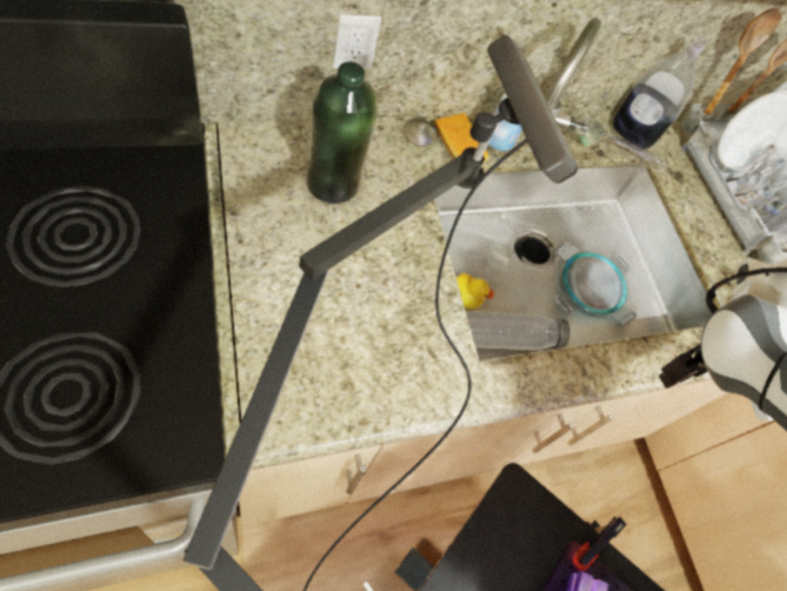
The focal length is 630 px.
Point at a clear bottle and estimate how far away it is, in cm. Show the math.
Pixel: (528, 331)
Endpoints: (516, 349), (518, 313)
Size in the image = sqrt((518 - 516)^2 + (349 - 313)^2) = 36 px
True size: about 6.9 cm
Distance = focal length * true size / size in the image = 630 * 6.9 / 36 = 120.8 cm
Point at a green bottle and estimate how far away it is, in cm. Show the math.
Pixel: (331, 133)
Endpoints: (310, 133), (369, 146)
Size in the image = sqrt((369 - 310)^2 + (146 - 133)^2) = 60 px
True size: about 9.4 cm
Distance = focal length * true size / size in the image = 630 * 9.4 / 60 = 98.7 cm
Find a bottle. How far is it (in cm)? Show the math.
Pixel: (669, 79)
Endpoints: (636, 83), (681, 112)
Size in the image = sqrt((681 - 636)^2 + (112 - 83)^2) = 54 px
True size: about 11.0 cm
Distance = focal length * true size / size in the image = 630 * 11.0 / 54 = 128.3 cm
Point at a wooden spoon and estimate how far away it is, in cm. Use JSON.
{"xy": [785, 51], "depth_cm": 126.4}
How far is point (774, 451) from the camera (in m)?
1.41
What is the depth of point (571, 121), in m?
1.28
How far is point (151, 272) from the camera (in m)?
0.96
